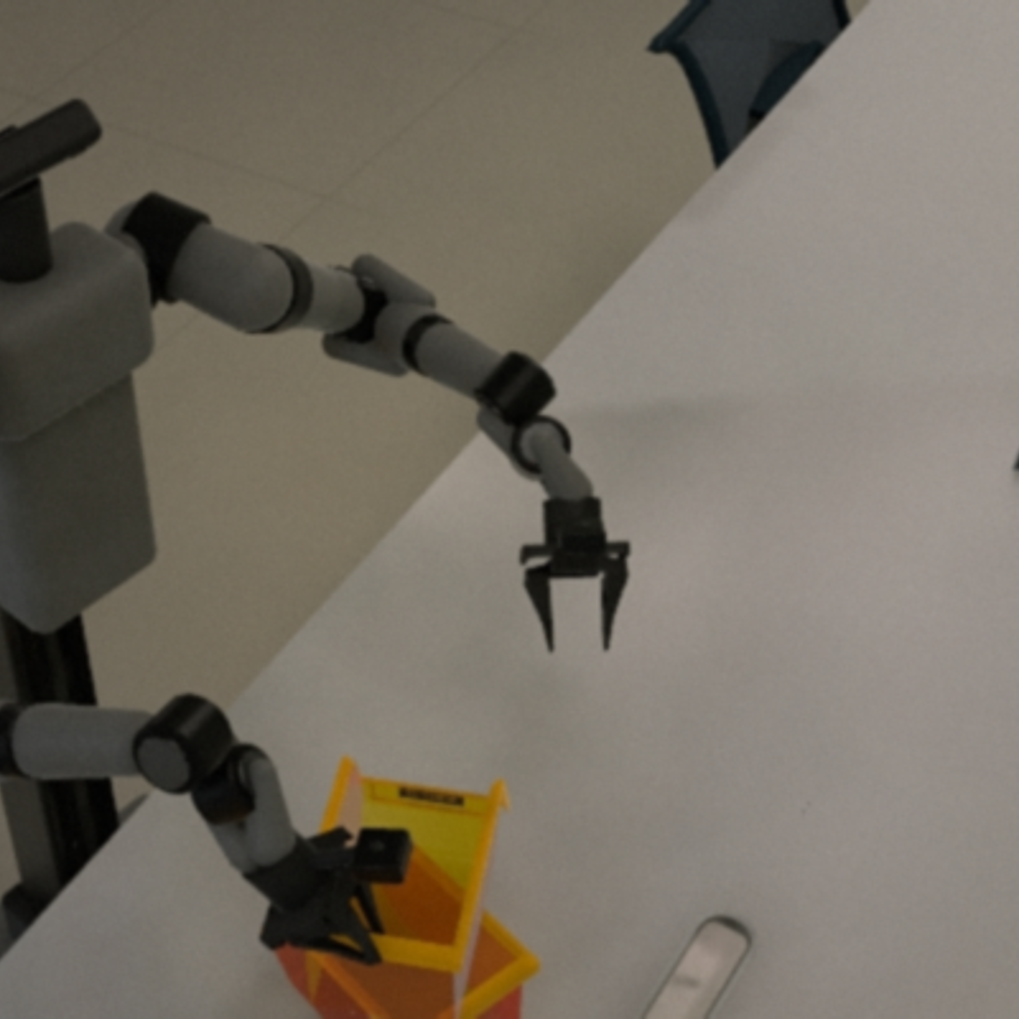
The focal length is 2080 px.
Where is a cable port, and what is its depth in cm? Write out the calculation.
Position in the image: (709, 979)
Opposite edges: (672, 958), (728, 993)
Apparent size = √((728 − 672)² + (993 − 958)²) = 66 px
Actual size ≈ 6.2 cm
Distance = focal length × actual size ÷ apparent size = 2080 × 6.2 ÷ 66 = 195.4 cm
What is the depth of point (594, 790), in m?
2.169
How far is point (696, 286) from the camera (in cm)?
280.7
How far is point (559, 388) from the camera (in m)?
2.660
